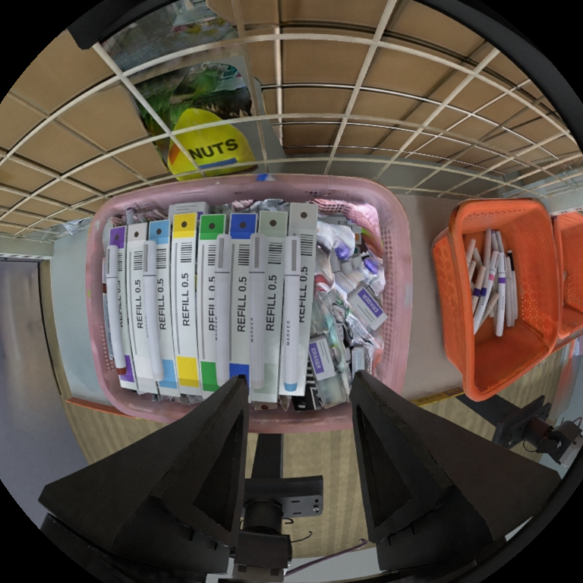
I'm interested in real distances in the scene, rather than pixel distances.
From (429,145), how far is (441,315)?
24.1 cm

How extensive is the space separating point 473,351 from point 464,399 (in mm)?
545

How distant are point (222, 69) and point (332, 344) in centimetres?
31.0

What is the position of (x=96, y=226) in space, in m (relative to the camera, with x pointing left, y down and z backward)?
(0.223, -0.074, -0.201)

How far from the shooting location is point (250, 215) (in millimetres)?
210

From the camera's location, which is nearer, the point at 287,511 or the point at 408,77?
the point at 408,77

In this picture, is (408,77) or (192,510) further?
(408,77)

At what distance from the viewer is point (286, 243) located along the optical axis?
20.1 centimetres

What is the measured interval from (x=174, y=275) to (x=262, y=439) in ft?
1.48

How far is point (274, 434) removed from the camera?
19.63 inches

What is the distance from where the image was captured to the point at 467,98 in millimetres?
116

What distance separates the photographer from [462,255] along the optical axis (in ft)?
0.68

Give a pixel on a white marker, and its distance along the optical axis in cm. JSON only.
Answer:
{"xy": [257, 366], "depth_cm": 20.5}

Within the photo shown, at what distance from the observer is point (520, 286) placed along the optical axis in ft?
0.96

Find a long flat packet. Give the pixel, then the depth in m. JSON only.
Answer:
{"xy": [181, 323], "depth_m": 0.214}

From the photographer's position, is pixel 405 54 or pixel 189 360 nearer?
pixel 405 54

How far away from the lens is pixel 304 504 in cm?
28.7

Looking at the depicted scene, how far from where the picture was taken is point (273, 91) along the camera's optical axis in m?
0.14

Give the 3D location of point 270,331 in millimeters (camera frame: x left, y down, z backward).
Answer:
(19, 36, -216)
